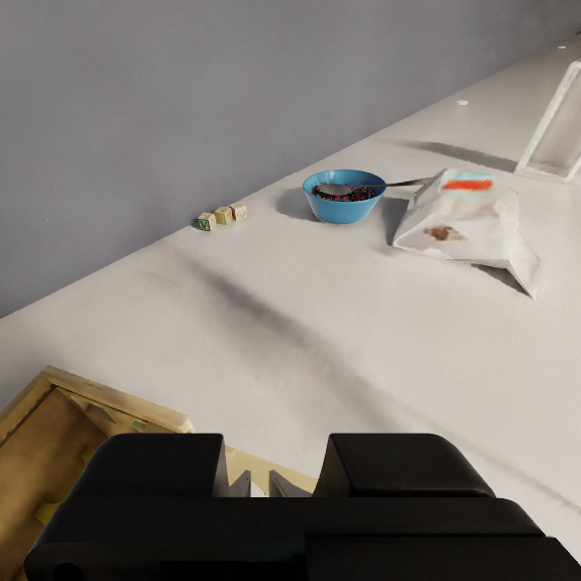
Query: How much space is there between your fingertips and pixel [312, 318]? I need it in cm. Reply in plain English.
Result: Close to 32.1 centimetres.
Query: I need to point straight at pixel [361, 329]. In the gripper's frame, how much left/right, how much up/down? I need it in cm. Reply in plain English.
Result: The alignment correction needed for pixel [361, 329] in the gripper's own frame is 15.7 centimetres to the right and 5.3 centimetres down.
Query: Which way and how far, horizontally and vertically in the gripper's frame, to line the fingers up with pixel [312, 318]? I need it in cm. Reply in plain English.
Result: Move 9.0 centimetres to the right and 4.7 centimetres down.
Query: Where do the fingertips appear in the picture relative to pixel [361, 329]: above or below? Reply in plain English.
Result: In the picture, the fingertips are below pixel [361, 329].
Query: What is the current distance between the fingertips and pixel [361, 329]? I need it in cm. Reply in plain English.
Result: roughly 32.5 centimetres
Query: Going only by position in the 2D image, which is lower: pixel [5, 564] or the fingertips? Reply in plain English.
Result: Pixel [5, 564] is lower in the 2D image.
